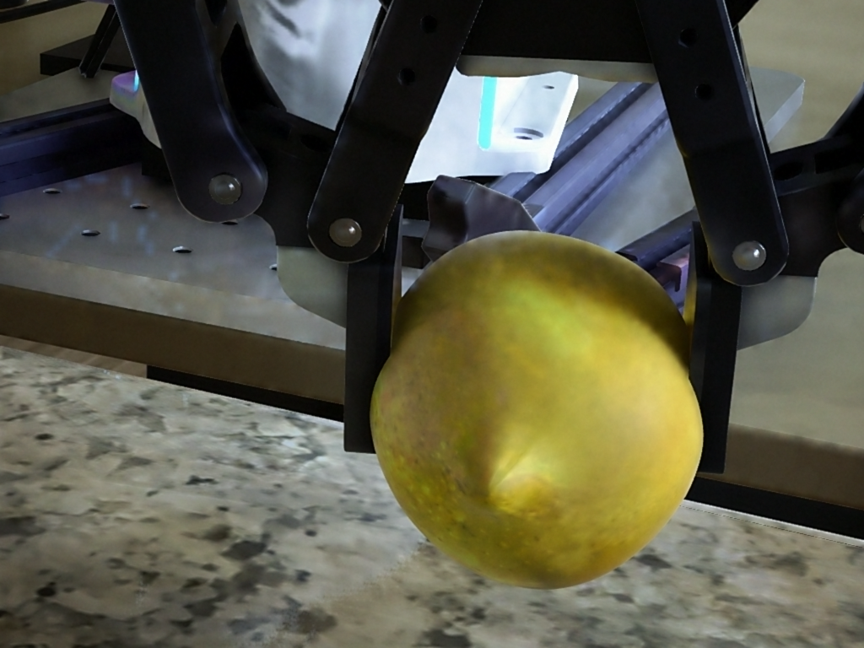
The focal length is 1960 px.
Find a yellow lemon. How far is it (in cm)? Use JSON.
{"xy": [475, 445], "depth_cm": 30.0}
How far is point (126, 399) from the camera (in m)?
0.462
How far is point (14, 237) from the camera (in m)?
0.710
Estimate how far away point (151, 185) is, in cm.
78.0
